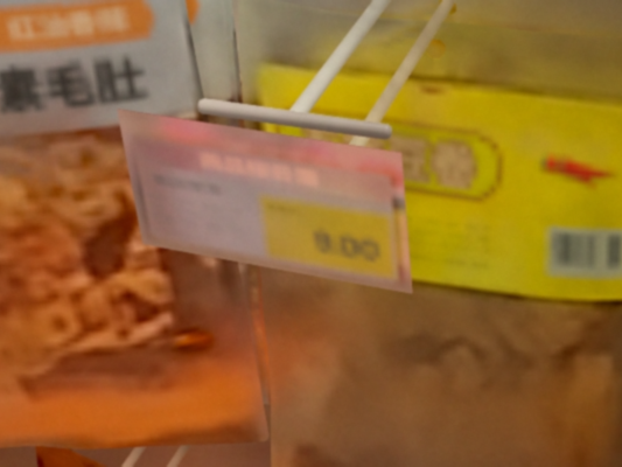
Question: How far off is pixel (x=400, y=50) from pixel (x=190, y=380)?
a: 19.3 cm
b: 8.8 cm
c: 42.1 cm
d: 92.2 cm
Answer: a

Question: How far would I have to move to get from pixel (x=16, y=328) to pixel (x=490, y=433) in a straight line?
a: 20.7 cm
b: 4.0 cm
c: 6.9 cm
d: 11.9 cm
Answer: a

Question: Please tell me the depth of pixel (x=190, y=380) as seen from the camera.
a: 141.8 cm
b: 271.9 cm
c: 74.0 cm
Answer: c

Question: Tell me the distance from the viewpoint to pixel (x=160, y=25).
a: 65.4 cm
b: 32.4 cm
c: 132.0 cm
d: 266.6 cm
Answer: a

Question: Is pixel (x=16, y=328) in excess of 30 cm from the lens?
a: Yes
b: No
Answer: a

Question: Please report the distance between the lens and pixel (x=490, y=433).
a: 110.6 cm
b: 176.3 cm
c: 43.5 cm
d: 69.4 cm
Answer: d

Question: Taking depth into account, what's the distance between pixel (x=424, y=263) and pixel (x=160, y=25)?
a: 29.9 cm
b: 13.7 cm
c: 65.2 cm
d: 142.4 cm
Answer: b

